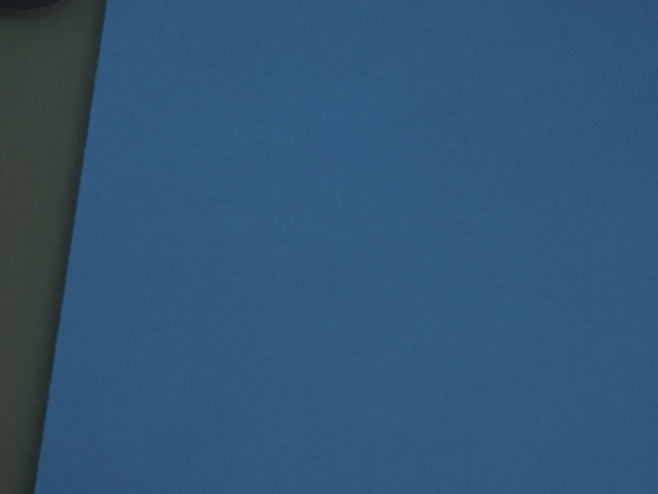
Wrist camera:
Input: Work out how far the point at column 341, row 169 is from the camera's viewpoint.
a: 340.5 centimeters b: 85.5 centimeters c: 679.5 centimeters d: 170.6 centimeters
Output: b: 85.5 centimeters
Input: What's the camera depth reading for the point at column 468, row 289?
a: 164.9 centimeters b: 82.9 centimeters
Output: b: 82.9 centimeters
Input: What distance separates the point at column 103, row 126 from the camera?
a: 86.7 centimeters b: 43.7 centimeters c: 22.1 centimeters
Output: a: 86.7 centimeters
